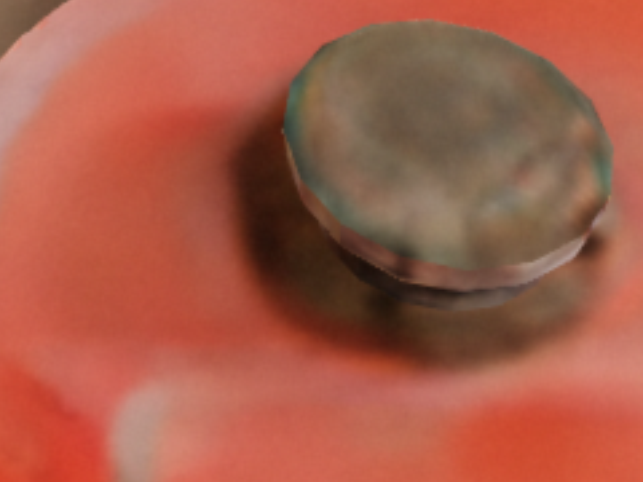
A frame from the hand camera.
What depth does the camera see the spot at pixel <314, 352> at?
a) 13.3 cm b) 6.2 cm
a

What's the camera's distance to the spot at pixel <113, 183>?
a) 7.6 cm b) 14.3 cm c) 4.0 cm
b

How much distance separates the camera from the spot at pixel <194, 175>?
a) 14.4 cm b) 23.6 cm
a

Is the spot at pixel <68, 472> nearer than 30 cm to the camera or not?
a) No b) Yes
b

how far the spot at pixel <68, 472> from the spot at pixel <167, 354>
1.2 cm

